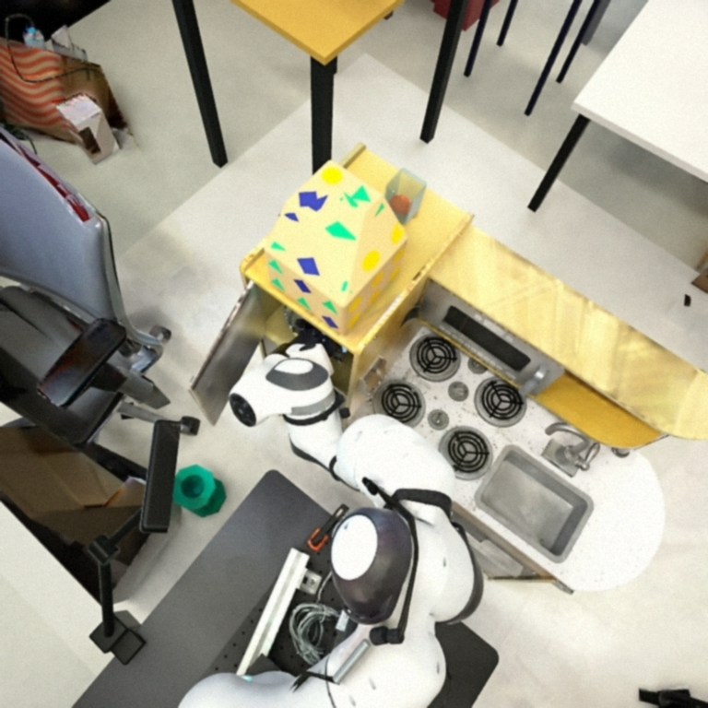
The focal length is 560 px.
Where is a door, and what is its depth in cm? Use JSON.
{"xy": [209, 379], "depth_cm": 104.8}
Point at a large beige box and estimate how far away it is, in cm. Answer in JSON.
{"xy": [335, 255], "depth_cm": 90.5}
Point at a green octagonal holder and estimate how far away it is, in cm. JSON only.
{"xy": [194, 489], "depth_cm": 174.9}
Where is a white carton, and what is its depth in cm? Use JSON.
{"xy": [87, 130], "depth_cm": 219.9}
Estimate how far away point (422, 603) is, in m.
0.618
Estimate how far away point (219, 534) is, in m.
1.166
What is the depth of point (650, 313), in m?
2.231
